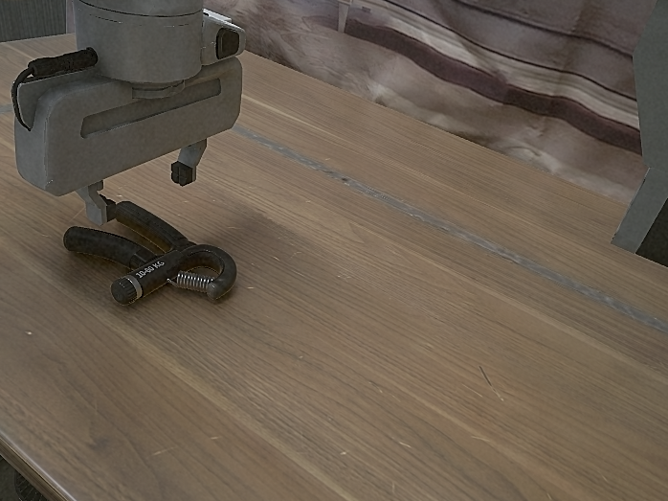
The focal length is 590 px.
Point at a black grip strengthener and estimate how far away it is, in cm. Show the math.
Location: (159, 270)
Edge pixels: (74, 226), (215, 299)
Apparent size = sqrt((215 - 74)^2 + (299 - 226)^2) = 159 px
True size ≈ 14.6 cm
Distance = focal length * true size / apparent size = 590 * 14.6 / 159 = 54.2 cm
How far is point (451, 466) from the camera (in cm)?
41.4
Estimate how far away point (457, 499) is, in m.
0.39
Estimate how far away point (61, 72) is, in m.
0.39
